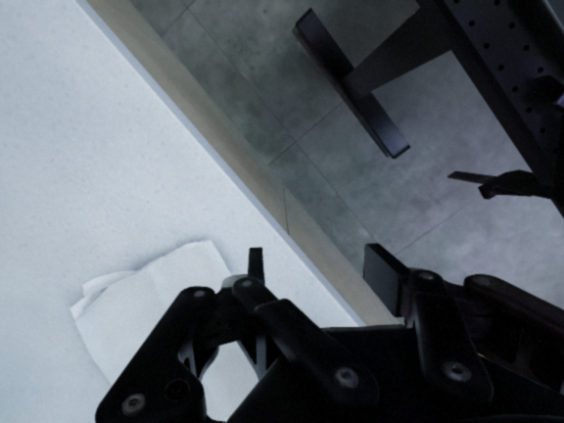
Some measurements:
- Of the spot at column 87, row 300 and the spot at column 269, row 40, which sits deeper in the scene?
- The spot at column 269, row 40.
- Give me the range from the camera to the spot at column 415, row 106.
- 43.9 in.
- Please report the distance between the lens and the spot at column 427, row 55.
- 21.8 in.
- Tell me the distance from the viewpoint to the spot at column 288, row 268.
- 12.8 in.
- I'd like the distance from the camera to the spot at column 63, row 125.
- 11.3 in.
